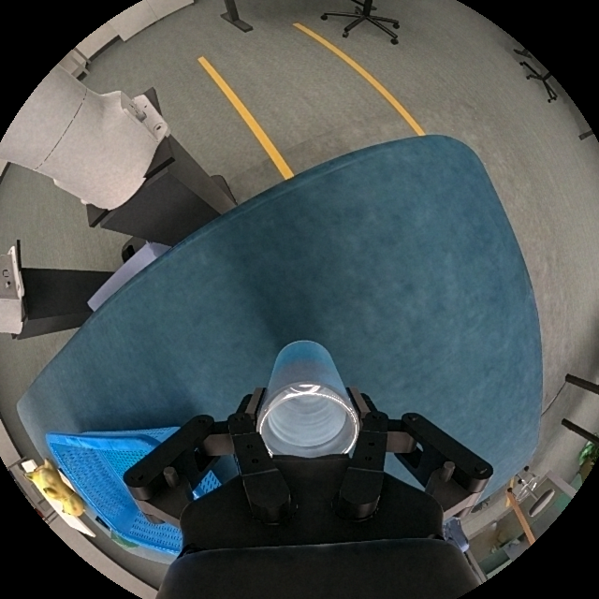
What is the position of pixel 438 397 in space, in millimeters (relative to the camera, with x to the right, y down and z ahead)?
(179, 126, 245)

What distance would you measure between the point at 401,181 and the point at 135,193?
0.35 m

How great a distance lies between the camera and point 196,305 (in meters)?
0.25

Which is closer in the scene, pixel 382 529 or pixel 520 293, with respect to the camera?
pixel 382 529

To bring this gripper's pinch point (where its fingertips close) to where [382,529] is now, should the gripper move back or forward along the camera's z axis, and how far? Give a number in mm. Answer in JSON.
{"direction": "back", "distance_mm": 106}

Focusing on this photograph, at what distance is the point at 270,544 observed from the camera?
0.120 ft

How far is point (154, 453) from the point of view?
0.07 m

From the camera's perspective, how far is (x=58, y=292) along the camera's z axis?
385 millimetres

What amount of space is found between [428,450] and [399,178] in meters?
0.27

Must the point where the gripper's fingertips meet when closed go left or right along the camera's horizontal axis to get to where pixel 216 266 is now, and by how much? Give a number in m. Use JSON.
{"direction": "left", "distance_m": 0.096}

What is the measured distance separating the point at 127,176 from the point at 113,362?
0.26 metres

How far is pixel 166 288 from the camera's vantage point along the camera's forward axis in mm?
247

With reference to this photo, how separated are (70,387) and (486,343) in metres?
0.69

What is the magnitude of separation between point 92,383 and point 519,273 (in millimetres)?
692

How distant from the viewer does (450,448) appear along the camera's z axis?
68 mm

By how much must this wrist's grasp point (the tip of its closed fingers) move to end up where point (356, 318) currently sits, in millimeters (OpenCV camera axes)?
(56, -48, 97)

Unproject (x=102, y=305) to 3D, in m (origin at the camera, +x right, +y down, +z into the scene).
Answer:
(-0.285, 0.009, 0.253)

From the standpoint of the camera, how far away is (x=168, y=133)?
229 millimetres

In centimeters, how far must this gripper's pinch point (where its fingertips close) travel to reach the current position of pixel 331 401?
2.7

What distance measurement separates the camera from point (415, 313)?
0.24m

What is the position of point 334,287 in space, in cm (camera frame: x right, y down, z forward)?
(3.7, -1.2, 24.1)

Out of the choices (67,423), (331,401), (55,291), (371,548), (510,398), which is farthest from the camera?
(55,291)

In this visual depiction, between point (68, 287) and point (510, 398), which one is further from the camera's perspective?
point (68, 287)

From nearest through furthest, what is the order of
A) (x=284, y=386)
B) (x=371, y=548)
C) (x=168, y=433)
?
(x=371, y=548), (x=284, y=386), (x=168, y=433)

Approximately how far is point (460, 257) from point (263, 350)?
25.8cm

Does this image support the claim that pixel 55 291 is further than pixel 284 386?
Yes

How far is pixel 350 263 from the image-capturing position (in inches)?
9.42
